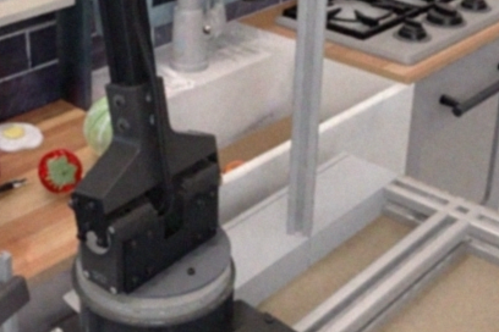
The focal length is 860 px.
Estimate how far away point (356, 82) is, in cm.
107.9
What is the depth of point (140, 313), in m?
0.479
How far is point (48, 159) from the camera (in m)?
0.768
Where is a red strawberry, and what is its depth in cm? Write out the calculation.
Position in the image: (56, 164)
Endpoints: (60, 148), (60, 194)
Size in pixels = 194 - 148 = 46 px
True size: about 4.0 cm
Depth = focal length * true size / size in pixels = 860 * 4.0 / 46 = 74.8 cm
